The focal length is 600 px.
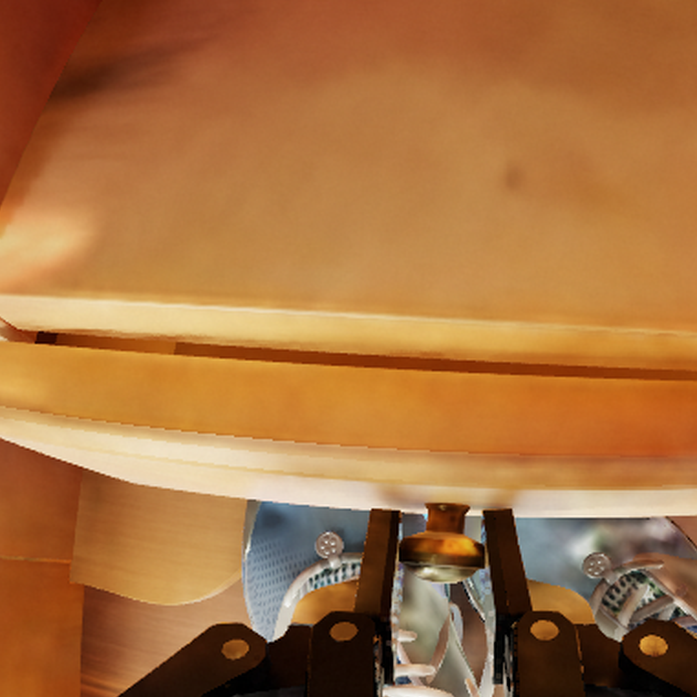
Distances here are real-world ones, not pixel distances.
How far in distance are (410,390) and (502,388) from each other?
0.61 inches

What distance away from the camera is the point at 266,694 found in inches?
3.59

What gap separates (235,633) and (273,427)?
0.038 metres

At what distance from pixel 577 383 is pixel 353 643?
0.059m

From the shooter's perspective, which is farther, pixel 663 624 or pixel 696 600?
pixel 696 600

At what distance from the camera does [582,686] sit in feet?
0.259

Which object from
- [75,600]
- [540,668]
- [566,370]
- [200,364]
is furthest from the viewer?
[75,600]

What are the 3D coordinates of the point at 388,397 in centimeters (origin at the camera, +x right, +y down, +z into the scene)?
(0.7, 0.8, 10.1)

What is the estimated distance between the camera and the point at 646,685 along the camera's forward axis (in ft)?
0.260

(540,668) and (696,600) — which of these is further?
(696,600)

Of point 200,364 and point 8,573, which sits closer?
point 200,364

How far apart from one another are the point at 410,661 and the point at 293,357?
0.124 meters

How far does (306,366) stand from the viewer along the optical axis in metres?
0.105

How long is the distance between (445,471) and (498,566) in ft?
0.105

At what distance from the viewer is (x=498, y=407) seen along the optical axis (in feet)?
0.322

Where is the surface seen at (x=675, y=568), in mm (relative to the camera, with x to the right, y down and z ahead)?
(143, 101, 229)

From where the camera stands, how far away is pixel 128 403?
4.20 inches

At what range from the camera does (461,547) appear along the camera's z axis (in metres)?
0.122

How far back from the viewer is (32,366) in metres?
0.112

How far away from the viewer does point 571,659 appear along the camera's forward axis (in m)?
0.085

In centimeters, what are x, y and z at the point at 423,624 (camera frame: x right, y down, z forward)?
(2.8, 11.2, 22.5)

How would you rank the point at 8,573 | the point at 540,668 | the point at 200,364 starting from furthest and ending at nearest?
the point at 8,573 → the point at 200,364 → the point at 540,668
